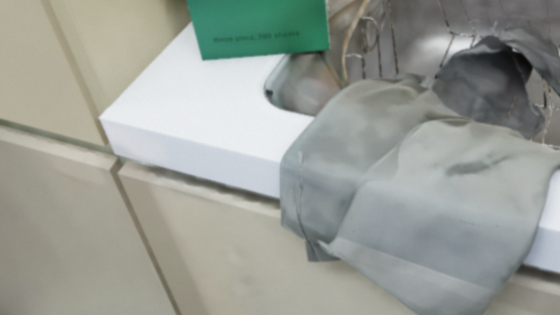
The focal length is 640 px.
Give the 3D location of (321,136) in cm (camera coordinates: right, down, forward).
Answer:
(3.2, -1.6, 49.9)

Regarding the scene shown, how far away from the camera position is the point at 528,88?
0.805 m

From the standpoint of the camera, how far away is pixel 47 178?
2.400 feet

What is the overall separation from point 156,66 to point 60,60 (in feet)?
0.317

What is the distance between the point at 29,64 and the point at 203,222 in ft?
0.721

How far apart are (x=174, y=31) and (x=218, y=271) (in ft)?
0.863

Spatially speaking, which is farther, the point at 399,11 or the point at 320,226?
the point at 399,11

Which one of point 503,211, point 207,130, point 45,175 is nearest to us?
point 503,211

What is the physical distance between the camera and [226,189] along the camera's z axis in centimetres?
61.4

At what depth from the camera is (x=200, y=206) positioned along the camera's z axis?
627mm

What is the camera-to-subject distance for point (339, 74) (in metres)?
0.672

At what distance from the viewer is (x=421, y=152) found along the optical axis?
1.553 ft

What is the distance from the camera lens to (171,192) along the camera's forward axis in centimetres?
63.2

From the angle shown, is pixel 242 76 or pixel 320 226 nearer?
pixel 320 226

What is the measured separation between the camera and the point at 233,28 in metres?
0.583

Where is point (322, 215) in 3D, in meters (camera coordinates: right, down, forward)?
(0.033, 0.045, 0.497)

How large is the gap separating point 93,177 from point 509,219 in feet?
1.423

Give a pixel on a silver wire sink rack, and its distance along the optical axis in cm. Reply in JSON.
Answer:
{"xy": [344, 52], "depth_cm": 59.9}
